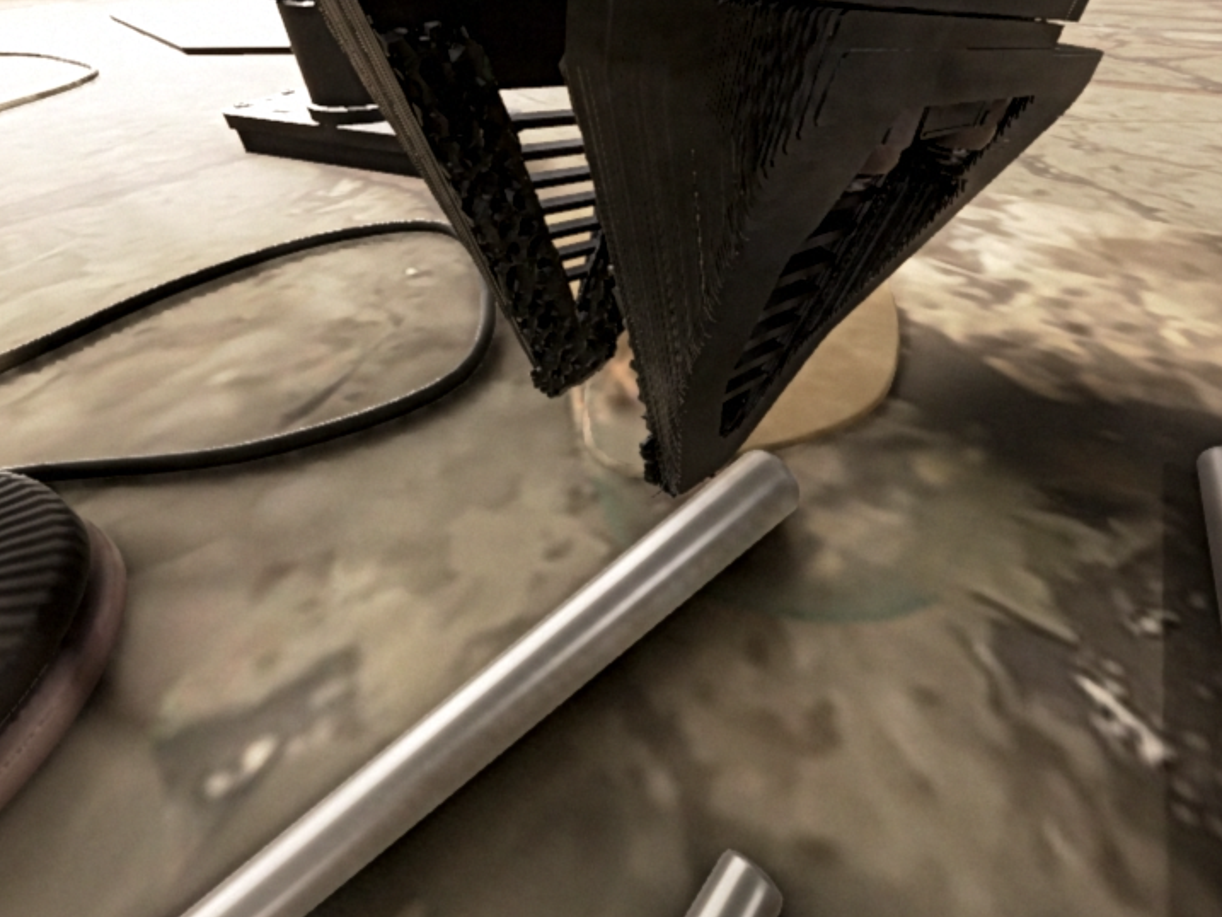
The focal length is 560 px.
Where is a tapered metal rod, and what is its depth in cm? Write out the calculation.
Position in the image: (484, 726)
Edges: (381, 751), (431, 811)
Size in the image = √((431 - 381)² + (811 - 751)²) = 78 px
Actual size ≈ 1.3 cm
Distance = focal length · actual size / size in the image = 560 · 1.3 / 78 = 9.3 cm
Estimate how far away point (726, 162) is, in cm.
3.8
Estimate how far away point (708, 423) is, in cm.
8.6
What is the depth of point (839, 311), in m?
0.085
